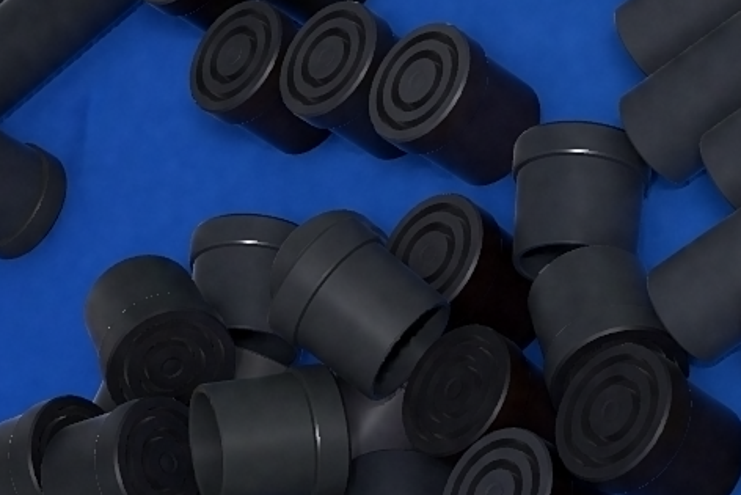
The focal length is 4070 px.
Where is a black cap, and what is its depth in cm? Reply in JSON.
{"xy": [685, 432], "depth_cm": 89.1}
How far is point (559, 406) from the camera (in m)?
0.91
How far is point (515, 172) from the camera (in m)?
0.97
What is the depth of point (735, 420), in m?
0.91
